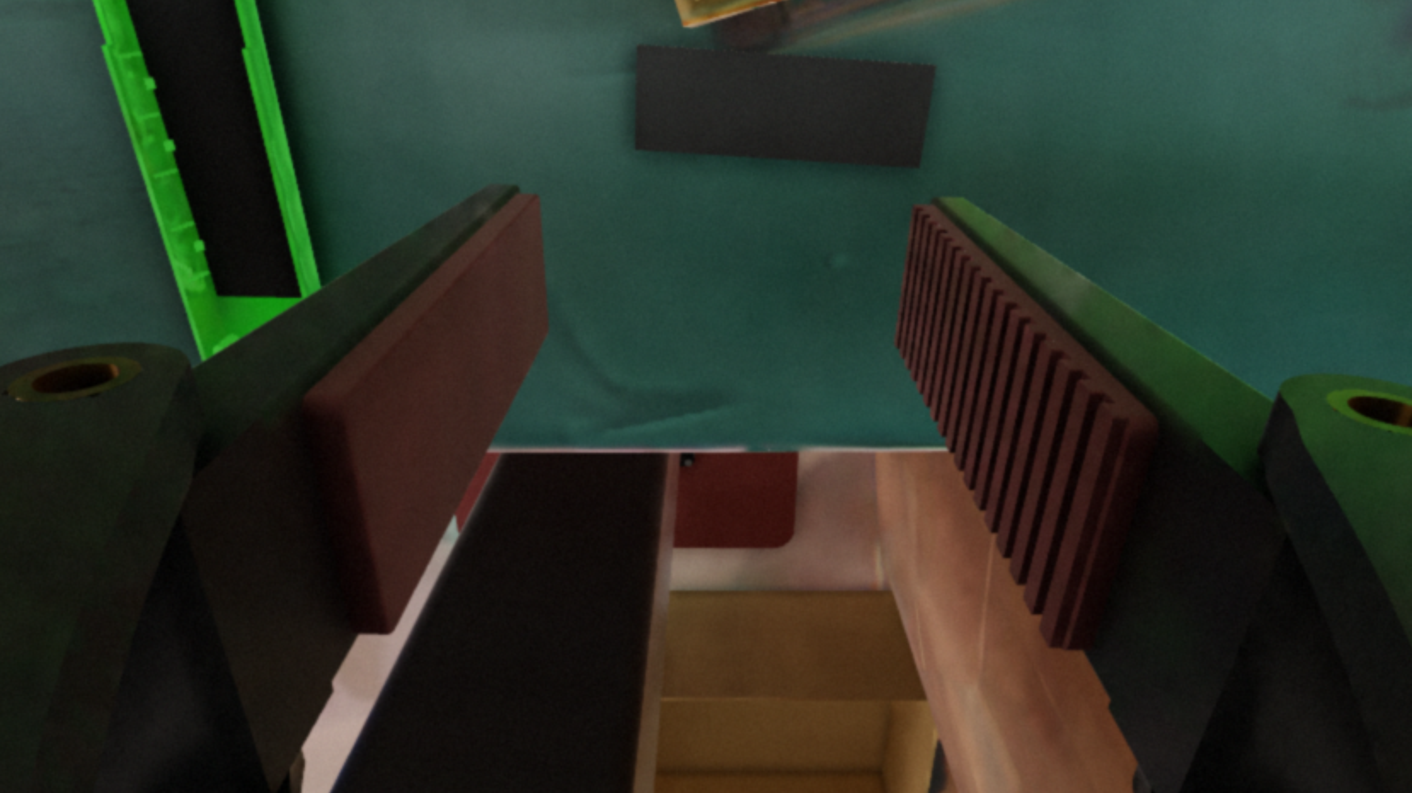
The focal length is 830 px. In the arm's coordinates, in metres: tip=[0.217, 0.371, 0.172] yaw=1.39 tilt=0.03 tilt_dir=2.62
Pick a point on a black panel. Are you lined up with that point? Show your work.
Black panel: at (789, 121)
Going straight down, the gripper lands at: (717, 138)
Offset right in the image ≈ 0.023 m
Offset up in the image ≈ 0.005 m
Image right, in the arm's axes = (cos(yaw), sin(yaw)) = (cos(1.39), sin(1.39)) = (0.180, 0.984)
Image up, in the arm's axes = (-sin(yaw), cos(yaw)) = (-0.984, 0.180)
Move = offset right · image right + offset up · image up = 0.023 · (0.180, 0.984) + 0.005 · (-0.984, 0.180) = (-0.001, 0.024) m
Goal = tip + move = (0.217, 0.371) + (-0.001, 0.024) = (0.216, 0.395) m
Distance to move = √((-0.001)² + 0.024²) = 0.024 m
Lined up (within 0.02 m)? 0.024 ≥ 0.02, so no
